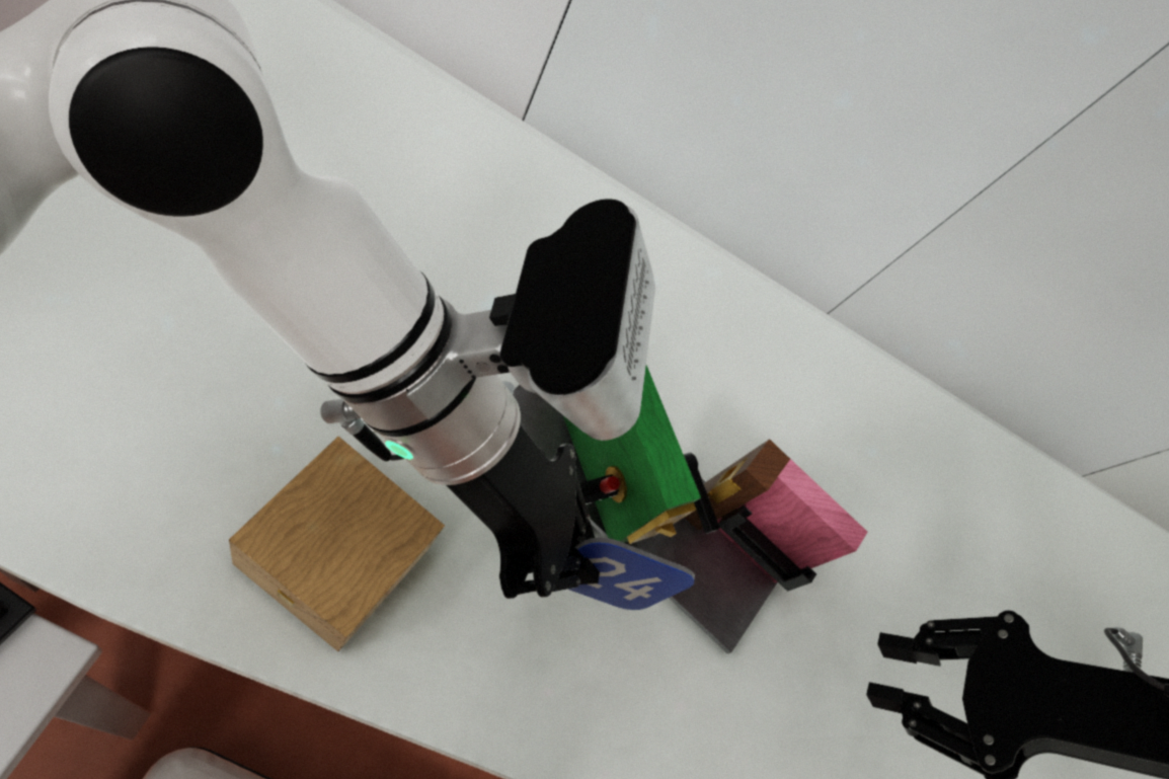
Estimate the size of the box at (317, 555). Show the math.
Physical span ≈ 11.2 cm
Endpoints: (278, 602), (386, 476)
Span in the image = √((386 - 278)² + (602 - 476)²) = 166 px
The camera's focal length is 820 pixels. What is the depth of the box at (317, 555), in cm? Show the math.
Distance from the camera = focal length × physical span / span in the image = 820 × 11.2 / 166 = 55.3 cm
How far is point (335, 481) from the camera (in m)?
0.573
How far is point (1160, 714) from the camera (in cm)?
40.0
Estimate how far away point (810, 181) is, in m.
0.783
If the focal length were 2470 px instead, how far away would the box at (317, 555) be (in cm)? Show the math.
Distance from the camera = focal length × physical span / span in the image = 2470 × 11.2 / 166 = 166.7 cm
